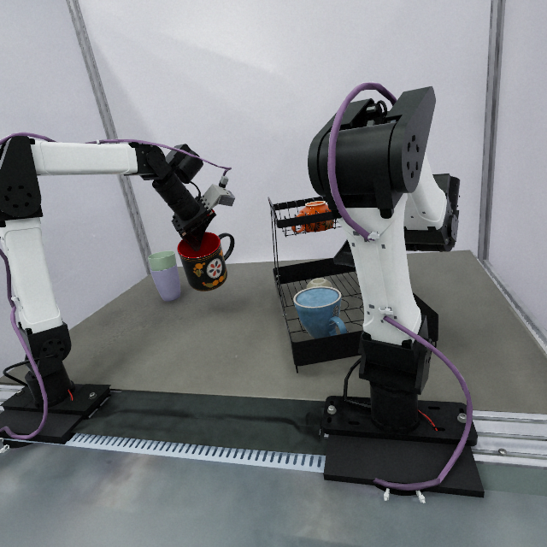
distance from camera to the purple cup at (x=171, y=288) - 107 centimeters
the black dish rack at (x=323, y=350) distance from lens - 64 centimeters
the black patterned cup at (x=205, y=268) vs the spot at pixel (x=357, y=369) nearer - the spot at pixel (x=357, y=369)
estimated depth of the light green cup at (x=165, y=260) - 104 centimeters
the spot at pixel (x=321, y=342) depth - 64 centimeters
the spot at pixel (x=426, y=544) or the spot at pixel (x=109, y=343) farther away - the spot at pixel (x=109, y=343)
more distant of the spot at pixel (x=27, y=507) / the spot at pixel (x=261, y=264) - the spot at pixel (x=261, y=264)
